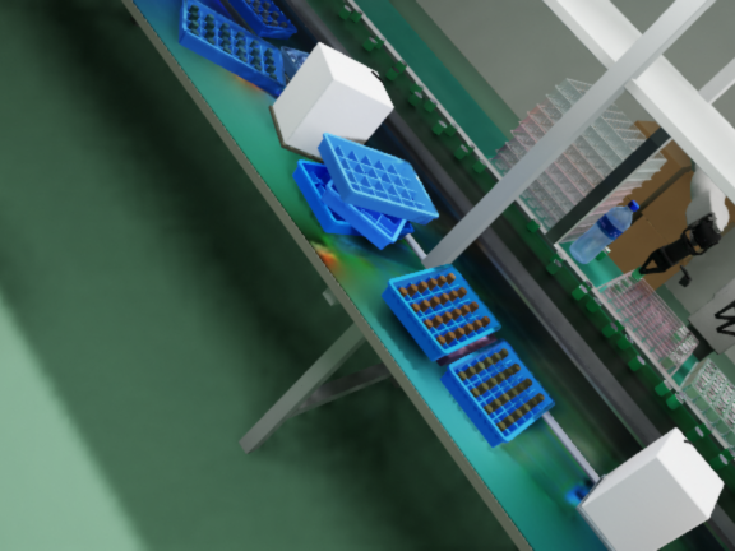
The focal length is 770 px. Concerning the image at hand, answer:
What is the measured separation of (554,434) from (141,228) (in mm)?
1414

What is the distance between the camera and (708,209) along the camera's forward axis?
2.22m

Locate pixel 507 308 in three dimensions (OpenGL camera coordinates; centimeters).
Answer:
(32.7, -7.6, -179.9)

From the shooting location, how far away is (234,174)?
2.87 metres

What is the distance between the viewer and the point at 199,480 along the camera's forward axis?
188.3 centimetres

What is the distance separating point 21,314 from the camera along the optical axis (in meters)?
1.89

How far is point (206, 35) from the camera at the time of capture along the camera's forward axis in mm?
1682

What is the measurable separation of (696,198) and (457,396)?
133.0cm

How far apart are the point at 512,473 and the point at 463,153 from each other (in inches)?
44.15

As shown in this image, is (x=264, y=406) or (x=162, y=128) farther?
(x=162, y=128)

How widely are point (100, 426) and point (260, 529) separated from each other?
455mm

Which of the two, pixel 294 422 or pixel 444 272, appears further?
pixel 294 422

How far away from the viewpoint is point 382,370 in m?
2.30

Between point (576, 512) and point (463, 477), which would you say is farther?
point (463, 477)

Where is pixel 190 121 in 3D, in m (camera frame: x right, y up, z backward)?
(-0.659, 0.575, -2.924)

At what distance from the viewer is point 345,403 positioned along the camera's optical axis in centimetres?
239.9

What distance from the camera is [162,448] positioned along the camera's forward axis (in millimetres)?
1879
